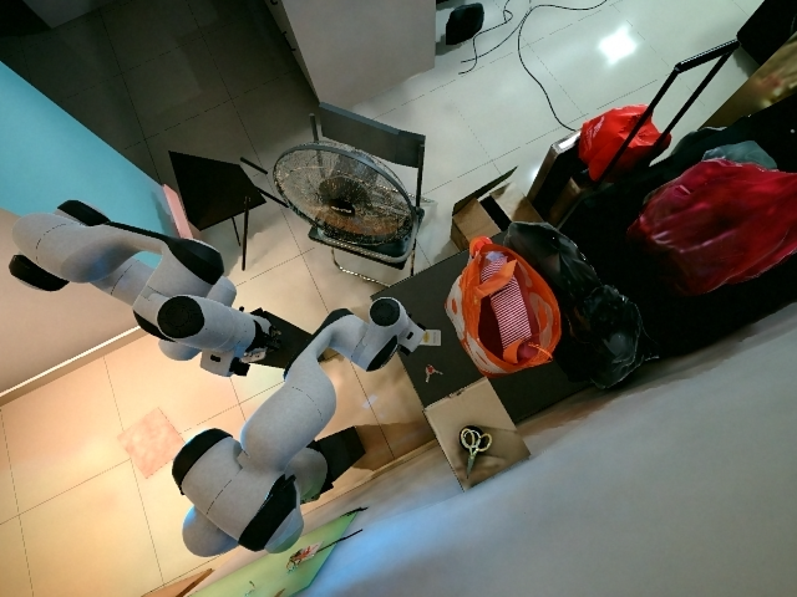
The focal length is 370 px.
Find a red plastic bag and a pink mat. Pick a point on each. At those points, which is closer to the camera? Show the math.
Red plastic bag: pixel (681, 234), depth: about 84.3 cm
Pink mat: pixel (156, 443), depth: about 188.7 cm
Comparison: 84.3 < 188.7
Closer to the camera: red plastic bag
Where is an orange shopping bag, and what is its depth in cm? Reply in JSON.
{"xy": [541, 312], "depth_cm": 95.6}
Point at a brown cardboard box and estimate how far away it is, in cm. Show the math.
Position in the image: (473, 412)
Edges: (442, 450), (509, 416)
Span in the image = sqrt((509 - 442)^2 + (450 - 416)^2) = 75 px
Real span: about 16.3 cm
Depth = focal length * real span / span in the image = 370 * 16.3 / 75 = 80.4 cm
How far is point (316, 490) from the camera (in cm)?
116.2
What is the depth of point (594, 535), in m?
0.40
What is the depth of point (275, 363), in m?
1.56
